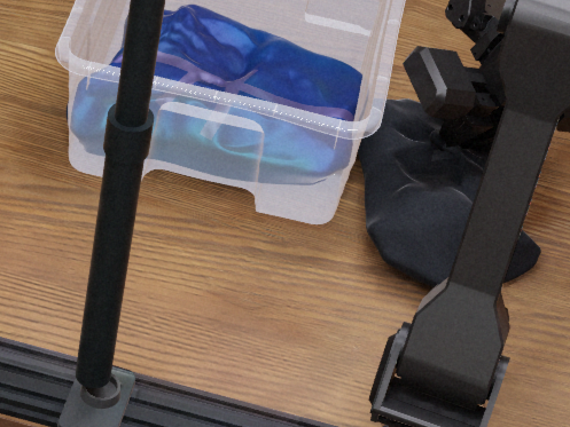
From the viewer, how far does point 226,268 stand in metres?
1.80

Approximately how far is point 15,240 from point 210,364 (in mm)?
202

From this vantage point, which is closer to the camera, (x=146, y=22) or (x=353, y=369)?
(x=146, y=22)

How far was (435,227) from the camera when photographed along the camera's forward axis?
1.78 m

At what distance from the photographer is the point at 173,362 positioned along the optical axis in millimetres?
1713

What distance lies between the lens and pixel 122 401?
1.64 m

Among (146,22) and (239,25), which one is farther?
(239,25)

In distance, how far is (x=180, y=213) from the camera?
1836 millimetres

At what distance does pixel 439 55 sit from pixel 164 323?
1.048 ft

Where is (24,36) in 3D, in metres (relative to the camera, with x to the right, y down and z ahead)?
(-0.240, -0.164, 1.971)

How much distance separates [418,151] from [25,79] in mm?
361

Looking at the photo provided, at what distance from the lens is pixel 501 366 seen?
5.105 feet

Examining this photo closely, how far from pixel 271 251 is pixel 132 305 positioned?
0.14 metres

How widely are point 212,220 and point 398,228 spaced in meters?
0.17

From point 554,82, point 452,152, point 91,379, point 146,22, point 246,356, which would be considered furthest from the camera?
point 452,152

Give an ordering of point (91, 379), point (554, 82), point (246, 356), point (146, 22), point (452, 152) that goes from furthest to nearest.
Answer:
1. point (452, 152)
2. point (246, 356)
3. point (91, 379)
4. point (554, 82)
5. point (146, 22)

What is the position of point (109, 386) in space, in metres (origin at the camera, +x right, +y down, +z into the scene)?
(-0.135, 0.133, 1.647)

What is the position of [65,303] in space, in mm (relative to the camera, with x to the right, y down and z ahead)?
(-178, 74, 1740)

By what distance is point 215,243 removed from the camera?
1.82m

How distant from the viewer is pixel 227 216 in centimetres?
184.2

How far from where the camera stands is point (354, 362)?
1.74 metres

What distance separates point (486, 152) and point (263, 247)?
0.23 m

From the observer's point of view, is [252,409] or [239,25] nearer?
[252,409]
